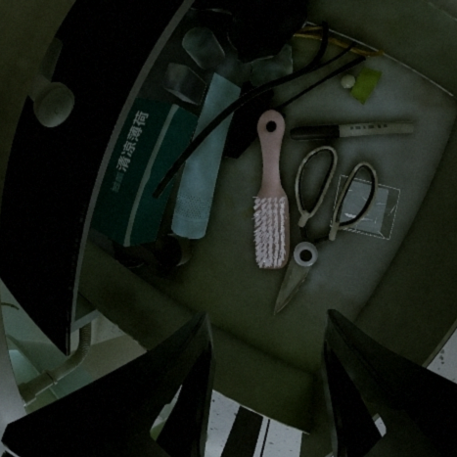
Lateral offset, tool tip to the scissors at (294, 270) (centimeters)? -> right: 3.0 centimetres
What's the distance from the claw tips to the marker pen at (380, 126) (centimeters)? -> roughly 21.7 centimetres
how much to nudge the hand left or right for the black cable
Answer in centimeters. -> left: 3.7 centimetres
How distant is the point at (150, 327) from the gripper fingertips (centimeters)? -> roughly 18.9 centimetres
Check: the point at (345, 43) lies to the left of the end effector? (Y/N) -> N
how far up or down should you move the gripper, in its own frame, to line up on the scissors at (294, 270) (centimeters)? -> down: 6.4 centimetres
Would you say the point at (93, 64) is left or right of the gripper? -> left
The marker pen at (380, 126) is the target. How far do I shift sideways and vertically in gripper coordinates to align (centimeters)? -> right: 11.3 centimetres, up: 7.8 centimetres
